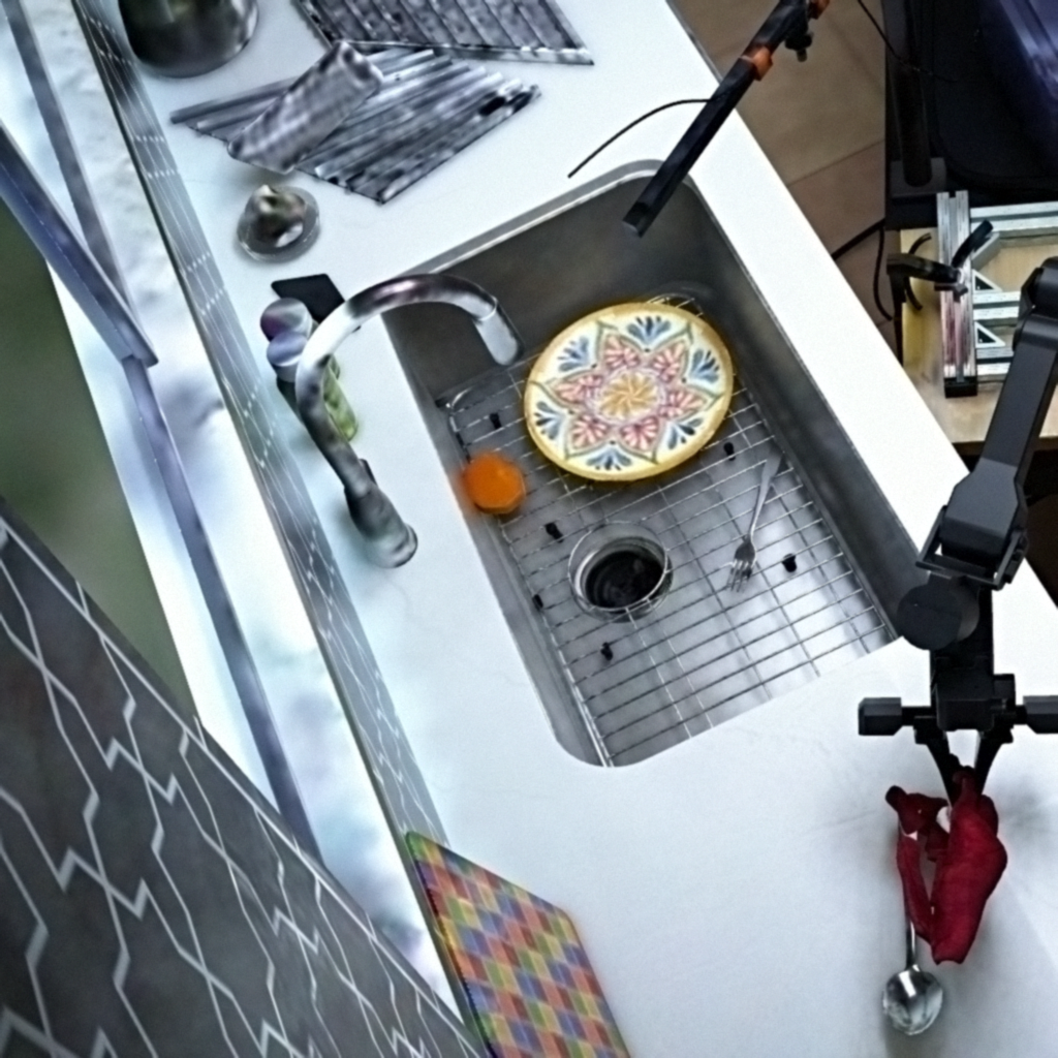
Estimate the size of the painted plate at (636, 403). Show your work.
Physical size ≈ 26.3 cm
Edges: (524, 392), (732, 392)
Apparent size = 732 - 524 = 208 px
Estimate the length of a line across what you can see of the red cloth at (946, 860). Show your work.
Physical size ≈ 9.9 cm
Edges: (899, 871), (1004, 847)
Apparent size = √((1004 - 899)² + (871 - 847)²) = 108 px
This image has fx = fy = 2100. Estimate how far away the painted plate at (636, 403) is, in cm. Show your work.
Distance = focal length · physical size / apparent size = 2100 · 26.3 / 208 = 265.5 cm
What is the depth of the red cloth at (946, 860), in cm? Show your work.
Distance = focal length · physical size / apparent size = 2100 · 9.9 / 108 = 192.5 cm
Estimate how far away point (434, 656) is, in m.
2.233
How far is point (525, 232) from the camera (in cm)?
253.9
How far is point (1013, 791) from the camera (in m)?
2.001
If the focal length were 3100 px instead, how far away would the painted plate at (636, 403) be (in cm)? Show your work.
Distance = focal length · physical size / apparent size = 3100 · 26.3 / 208 = 392.0 cm
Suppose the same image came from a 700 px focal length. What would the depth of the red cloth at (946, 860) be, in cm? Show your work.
Distance = focal length · physical size / apparent size = 700 · 9.9 / 108 = 64.2 cm
